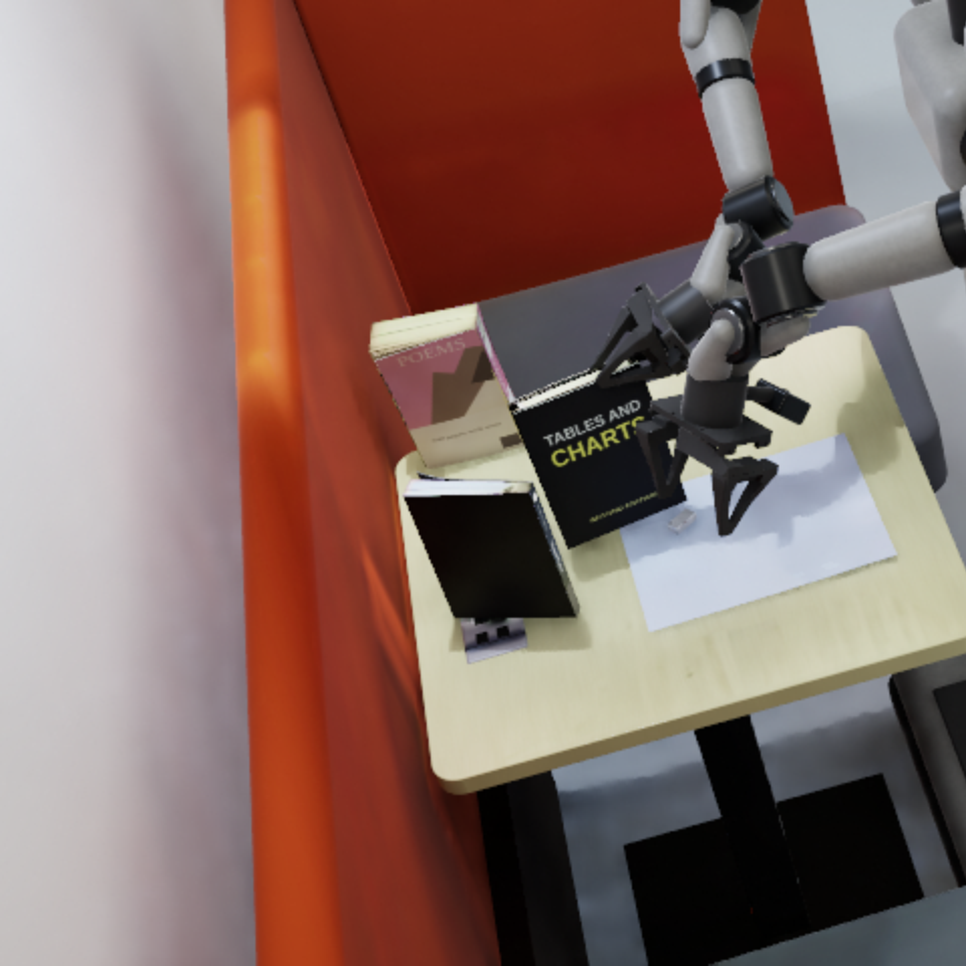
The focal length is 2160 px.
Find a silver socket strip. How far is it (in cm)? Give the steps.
Location: (506, 638)
Endpoints: (463, 641), (525, 631)
Size in the image = sqrt((525 - 463)^2 + (641 - 631)^2) = 63 px
Actual size: about 7.0 cm
Distance = focal length * actual size / size in the image = 2160 * 7.0 / 63 = 240.0 cm
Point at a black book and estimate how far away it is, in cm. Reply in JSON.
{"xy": [508, 568], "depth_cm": 233.3}
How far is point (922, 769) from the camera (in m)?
2.908
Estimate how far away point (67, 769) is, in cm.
184.8
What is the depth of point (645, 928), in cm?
294.0
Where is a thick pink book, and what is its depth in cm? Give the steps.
Location: (443, 371)
Endpoints: (396, 404), (499, 364)
Size in the image = sqrt((499 - 396)^2 + (404 - 364)^2) = 110 px
Actual size: about 13.0 cm
Distance = focal length * actual size / size in the image = 2160 * 13.0 / 110 = 255.3 cm
